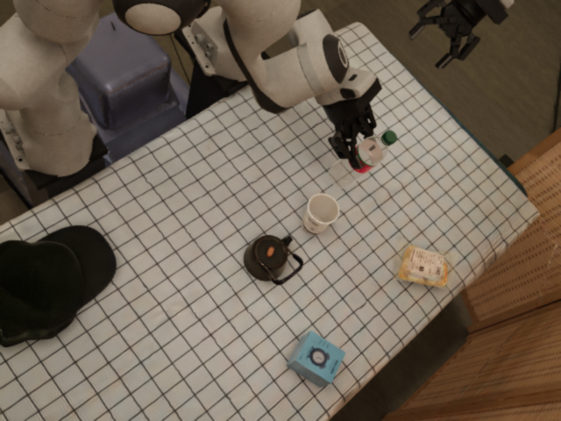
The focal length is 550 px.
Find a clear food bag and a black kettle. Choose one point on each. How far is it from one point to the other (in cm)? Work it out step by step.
Clear food bag: pixel (415, 263), depth: about 127.8 cm
Black kettle: pixel (267, 274), depth: about 115.2 cm
Offset across the image: about 33.9 cm
Depth offset = 127.8 - 115.2 = 12.6 cm
Total distance = sqrt(offset across the image^2 + depth offset^2) = sqrt(33.9^2 + 12.6^2) = 36.2 cm
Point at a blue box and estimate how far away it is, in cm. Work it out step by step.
Position in the image: (323, 353)
Edges: (296, 346), (336, 372)
Size in pixels = sqrt((336 - 296)^2 + (372 - 346)^2) = 48 px
True size: about 10.0 cm
Depth = focal length * true size / size in pixels = 550 * 10.0 / 48 = 114.6 cm
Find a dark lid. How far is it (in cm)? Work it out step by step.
Position in the image: (272, 247)
Edges: (257, 252), (283, 252)
Size in pixels = 283 - 257 = 26 px
True size: about 5.7 cm
Depth = focal length * true size / size in pixels = 550 * 5.7 / 26 = 120.6 cm
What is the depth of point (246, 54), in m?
0.87
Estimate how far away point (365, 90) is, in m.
1.06
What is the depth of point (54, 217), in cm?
114.7
